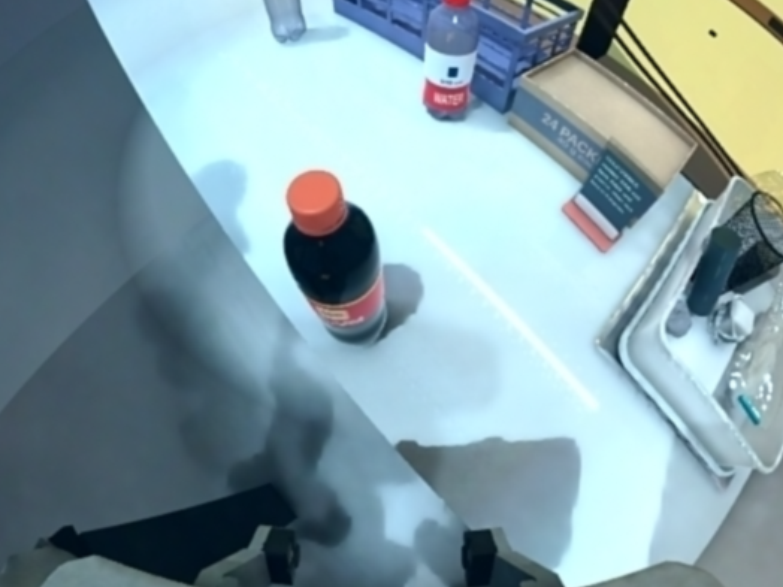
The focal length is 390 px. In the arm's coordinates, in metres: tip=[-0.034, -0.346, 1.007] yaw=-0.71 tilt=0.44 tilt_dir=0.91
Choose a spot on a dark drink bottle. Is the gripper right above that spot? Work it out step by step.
Dark drink bottle: at (342, 300)
Going straight down, the gripper lands at: (395, 448)
Offset right in the image: about -0.030 m
Offset up in the image: about 0.130 m
Image right, in the arm's axes = (cos(yaw), sin(yaw)) = (cos(-0.71), sin(-0.71)) = (0.758, -0.652)
Image up, in the arm's axes = (-sin(yaw), cos(yaw)) = (0.652, 0.758)
Move = offset right * image right + offset up * image up = -0.030 * (0.758, -0.652) + 0.130 * (0.652, 0.758) = (0.062, 0.118) m
Target = tip + move = (-0.034, -0.346) + (0.062, 0.118) = (0.028, -0.228) m
Distance to move = sqrt(0.062^2 + 0.118^2) = 0.133 m
Lined up (within 0.02 m)? 0.133 >= 0.02, so no
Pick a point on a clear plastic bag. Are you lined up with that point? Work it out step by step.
Clear plastic bag: at (756, 368)
Going straight down, the gripper lands at: (395, 448)
Offset right in the image: about 0.404 m
Offset up in the image: about 0.068 m
Image right, in the arm's axes = (cos(yaw), sin(yaw)) = (cos(-0.71), sin(-0.71)) = (0.758, -0.652)
Image up, in the arm's axes = (-sin(yaw), cos(yaw)) = (0.652, 0.758)
Move = offset right * image right + offset up * image up = 0.404 * (0.758, -0.652) + 0.068 * (0.652, 0.758) = (0.351, -0.212) m
Target = tip + move = (-0.034, -0.346) + (0.351, -0.212) = (0.317, -0.558) m
Distance to move = sqrt(0.351^2 + (-0.212)^2) = 0.410 m
Lined up (within 0.02 m)? 0.410 >= 0.02, so no
